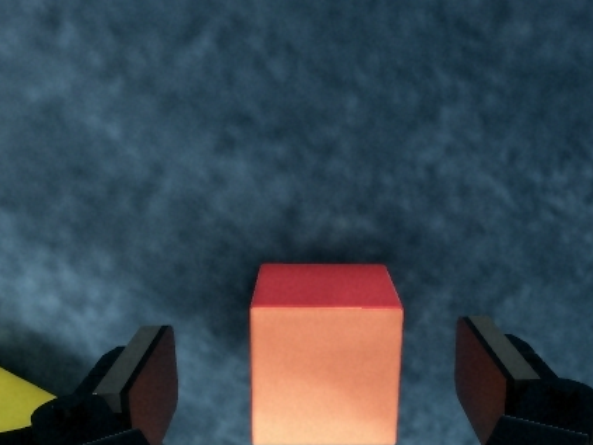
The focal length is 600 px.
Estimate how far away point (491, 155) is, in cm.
17.0
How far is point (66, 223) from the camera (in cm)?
17.0
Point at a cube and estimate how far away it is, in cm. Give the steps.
Position in the image: (332, 389)
Edge pixels: (250, 355), (400, 355)
Apparent size = 400 − 250 = 150 px
True size ≈ 3.6 cm
Depth = focal length × true size ÷ apparent size = 600 × 3.6 ÷ 150 = 14.4 cm
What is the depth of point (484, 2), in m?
0.159
